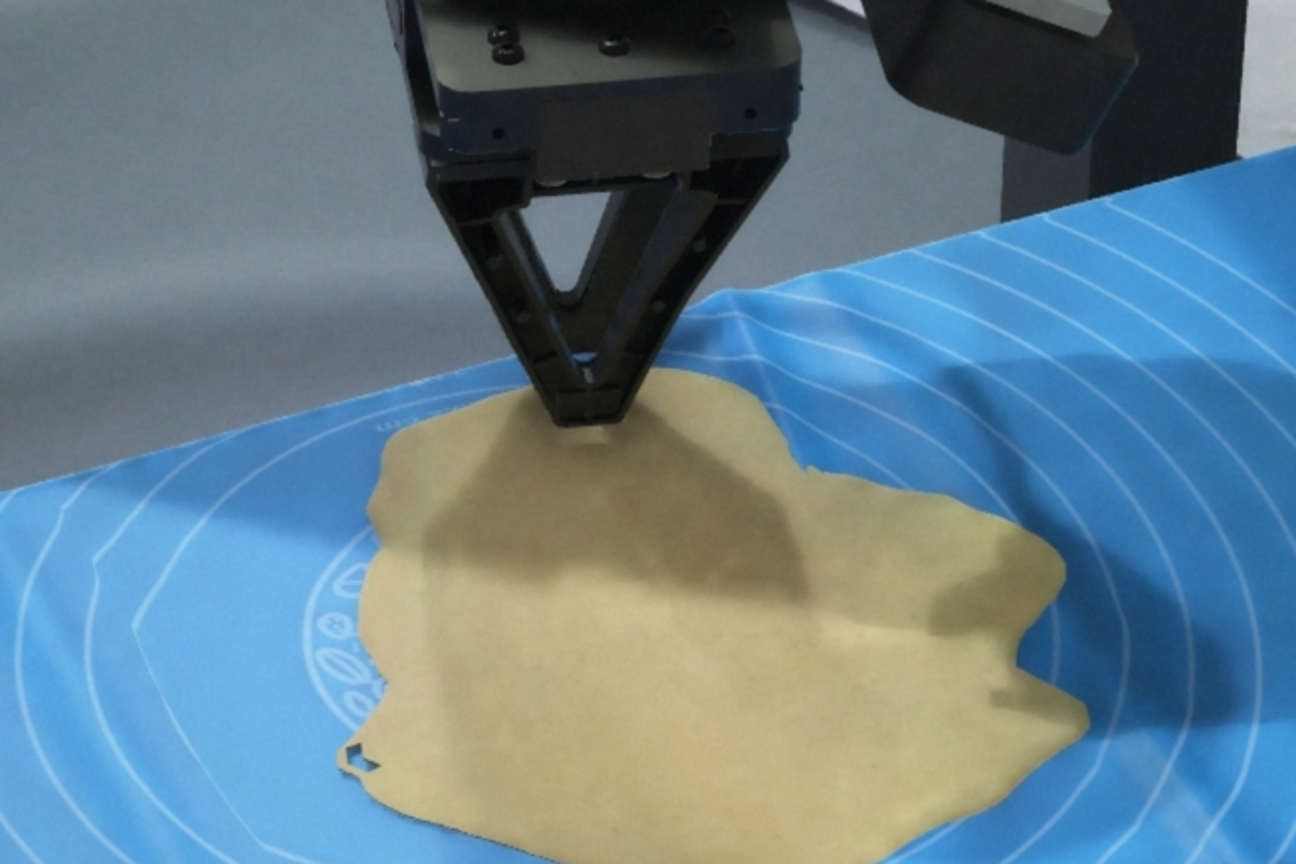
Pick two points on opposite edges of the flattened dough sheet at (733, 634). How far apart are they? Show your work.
True size: about 12.3 cm
Endpoints: (361, 589), (1020, 669)
Size in pixels = sqrt((1020 - 361)^2 + (669 - 589)^2) = 664 px
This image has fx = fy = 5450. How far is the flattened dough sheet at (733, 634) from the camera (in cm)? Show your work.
Depth = focal length * true size / size in pixels = 5450 * 12.3 / 664 = 101.0 cm
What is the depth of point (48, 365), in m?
1.426
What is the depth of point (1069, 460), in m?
1.045
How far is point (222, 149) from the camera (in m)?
1.516
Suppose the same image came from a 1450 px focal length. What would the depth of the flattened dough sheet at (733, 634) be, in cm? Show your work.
Depth = focal length * true size / size in pixels = 1450 * 12.3 / 664 = 26.9 cm
